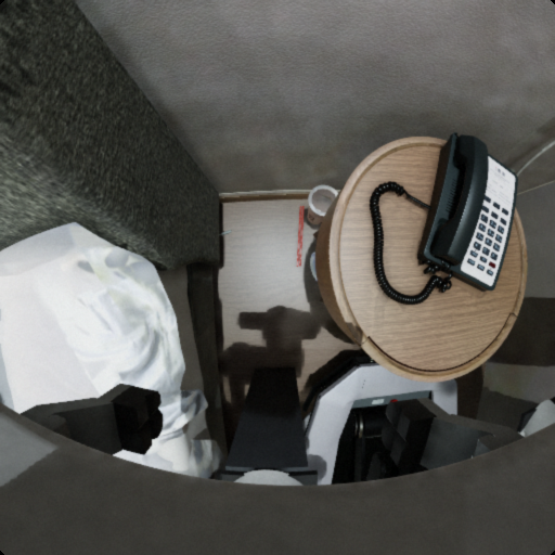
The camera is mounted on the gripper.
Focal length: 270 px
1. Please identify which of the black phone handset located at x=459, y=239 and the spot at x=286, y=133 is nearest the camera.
black phone handset located at x=459, y=239
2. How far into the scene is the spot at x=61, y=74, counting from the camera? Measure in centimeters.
13.0
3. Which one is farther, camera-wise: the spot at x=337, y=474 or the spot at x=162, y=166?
spot at x=337, y=474
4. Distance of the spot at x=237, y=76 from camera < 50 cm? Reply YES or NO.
YES
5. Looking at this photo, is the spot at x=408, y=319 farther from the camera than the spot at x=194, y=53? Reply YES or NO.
YES
